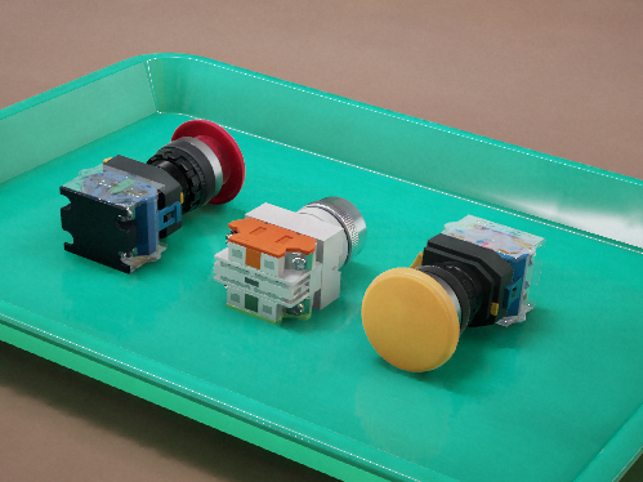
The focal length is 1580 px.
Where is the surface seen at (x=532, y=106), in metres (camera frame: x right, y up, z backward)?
(0.109, 0.070, -0.817)

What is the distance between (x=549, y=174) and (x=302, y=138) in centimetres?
12.3

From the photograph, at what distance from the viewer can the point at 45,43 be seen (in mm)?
863

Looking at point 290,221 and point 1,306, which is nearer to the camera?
point 1,306

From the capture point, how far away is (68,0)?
3.058 ft

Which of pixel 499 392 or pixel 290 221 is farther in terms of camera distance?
pixel 290 221

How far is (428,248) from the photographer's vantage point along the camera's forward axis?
588 millimetres

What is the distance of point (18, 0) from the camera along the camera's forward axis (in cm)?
92.7

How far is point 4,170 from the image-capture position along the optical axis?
27.03 inches

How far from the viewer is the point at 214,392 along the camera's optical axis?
0.498 m

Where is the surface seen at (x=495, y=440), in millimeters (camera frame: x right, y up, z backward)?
(58, -66, -526)

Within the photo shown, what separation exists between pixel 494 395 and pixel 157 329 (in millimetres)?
126

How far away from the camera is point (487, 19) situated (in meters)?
0.940

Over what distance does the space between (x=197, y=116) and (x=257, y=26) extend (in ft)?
0.514

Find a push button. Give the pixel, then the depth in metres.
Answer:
[159, 193], 0.626 metres

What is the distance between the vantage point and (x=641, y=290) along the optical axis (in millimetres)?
630

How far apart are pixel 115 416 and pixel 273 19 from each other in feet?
1.420

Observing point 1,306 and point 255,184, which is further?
point 255,184
